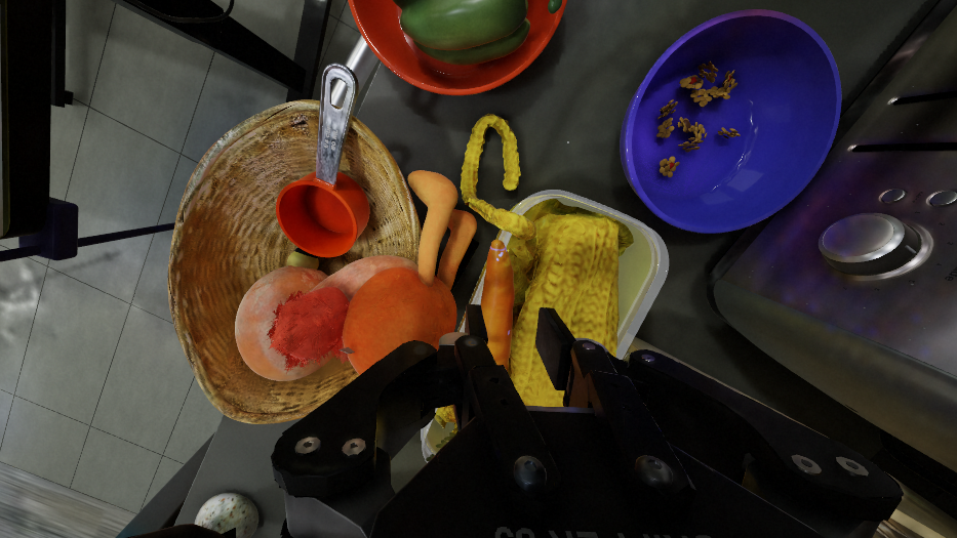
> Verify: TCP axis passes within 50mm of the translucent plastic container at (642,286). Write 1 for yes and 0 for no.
0
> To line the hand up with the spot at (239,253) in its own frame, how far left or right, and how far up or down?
201mm to the left, 12mm up
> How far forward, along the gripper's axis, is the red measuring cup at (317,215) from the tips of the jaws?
approx. 116mm
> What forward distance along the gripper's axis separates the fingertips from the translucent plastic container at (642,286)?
approx. 75mm
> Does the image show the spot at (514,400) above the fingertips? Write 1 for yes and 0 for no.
0
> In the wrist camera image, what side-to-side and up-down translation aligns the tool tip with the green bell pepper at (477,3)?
15mm to the left, 165mm up
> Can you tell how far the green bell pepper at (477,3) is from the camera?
approx. 183mm
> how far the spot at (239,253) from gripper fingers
approx. 227mm
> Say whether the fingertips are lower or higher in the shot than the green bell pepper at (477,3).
lower
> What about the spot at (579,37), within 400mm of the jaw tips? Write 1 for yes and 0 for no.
1
